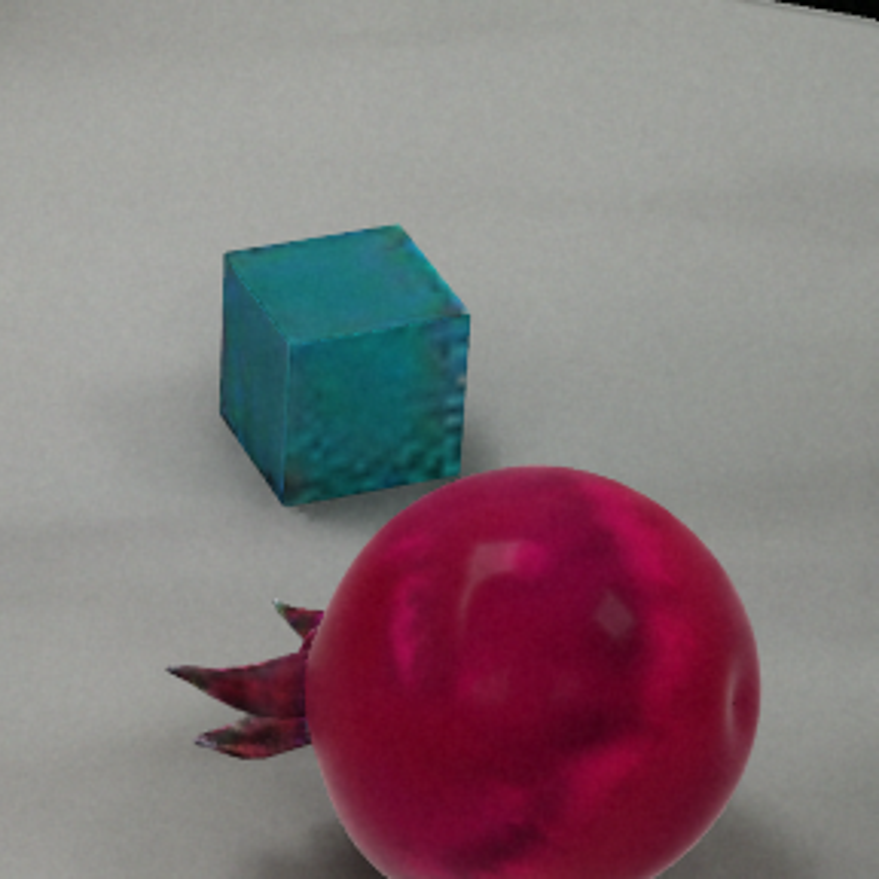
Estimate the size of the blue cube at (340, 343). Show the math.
Physical size ≈ 5.7 cm
Opposite edges: (323, 235), (365, 494)
Size in pixels = sqrt((365 - 323)^2 + (494 - 235)^2) = 262 px
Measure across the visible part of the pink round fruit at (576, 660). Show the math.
Physical size ≈ 8.3 cm
Opposite edges: (339, 820), (720, 564)
Size in pixels = sqrt((720 - 339)^2 + (820 - 564)^2) = 459 px
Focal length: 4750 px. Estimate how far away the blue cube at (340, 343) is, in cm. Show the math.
Distance from the camera = focal length * physical size / size in pixels = 4750 * 5.7 / 262 = 103.3 cm
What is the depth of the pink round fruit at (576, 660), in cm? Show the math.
Distance from the camera = focal length * physical size / size in pixels = 4750 * 8.3 / 459 = 85.9 cm
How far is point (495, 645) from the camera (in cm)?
83.5
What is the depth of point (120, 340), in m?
1.058
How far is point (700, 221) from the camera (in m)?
1.106
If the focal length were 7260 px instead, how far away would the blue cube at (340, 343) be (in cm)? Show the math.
Distance from the camera = focal length * physical size / size in pixels = 7260 * 5.7 / 262 = 157.9 cm
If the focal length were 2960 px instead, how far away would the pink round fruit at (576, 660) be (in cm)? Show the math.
Distance from the camera = focal length * physical size / size in pixels = 2960 * 8.3 / 459 = 53.5 cm
